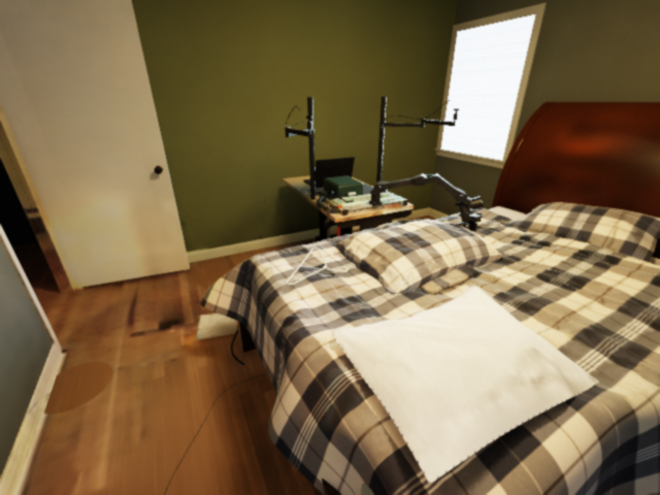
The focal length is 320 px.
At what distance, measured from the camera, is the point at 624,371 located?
3.110ft

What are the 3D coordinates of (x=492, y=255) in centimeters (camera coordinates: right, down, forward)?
(81.0, 3.9, 157.2)

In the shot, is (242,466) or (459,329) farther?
(242,466)

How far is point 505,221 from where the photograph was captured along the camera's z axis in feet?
7.01

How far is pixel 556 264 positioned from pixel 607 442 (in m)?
0.93

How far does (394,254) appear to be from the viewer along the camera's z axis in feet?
4.76

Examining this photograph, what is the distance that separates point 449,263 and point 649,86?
1.97 meters

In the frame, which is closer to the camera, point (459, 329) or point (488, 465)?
point (488, 465)

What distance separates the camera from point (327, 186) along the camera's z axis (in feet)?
7.68

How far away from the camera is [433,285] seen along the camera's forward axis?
1359mm

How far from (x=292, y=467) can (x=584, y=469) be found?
1.03 meters

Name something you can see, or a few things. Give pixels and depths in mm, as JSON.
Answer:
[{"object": "plaid pillow", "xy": [400, 248], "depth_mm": 1480}, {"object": "white pillow", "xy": [416, 367], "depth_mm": 839}]

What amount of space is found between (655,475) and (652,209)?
158.9cm

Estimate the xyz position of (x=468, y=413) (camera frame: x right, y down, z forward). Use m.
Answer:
(0.326, 0.389, 0.741)

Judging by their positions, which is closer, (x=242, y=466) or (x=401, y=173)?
(x=242, y=466)

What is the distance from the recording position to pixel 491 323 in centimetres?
101.2

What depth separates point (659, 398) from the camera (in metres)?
0.88

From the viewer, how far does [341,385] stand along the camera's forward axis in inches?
35.59
